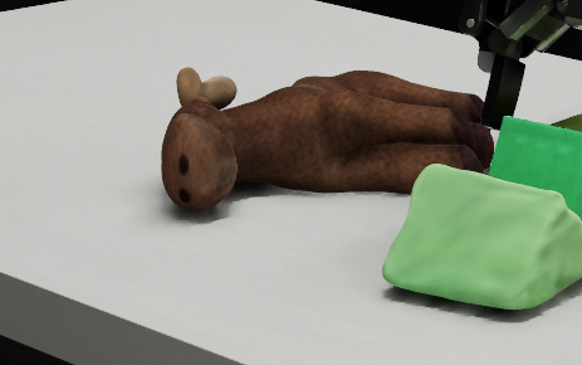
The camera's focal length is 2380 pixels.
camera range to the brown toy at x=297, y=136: 52 inches
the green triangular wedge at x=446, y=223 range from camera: 46 inches
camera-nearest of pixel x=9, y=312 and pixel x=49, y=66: pixel x=9, y=312
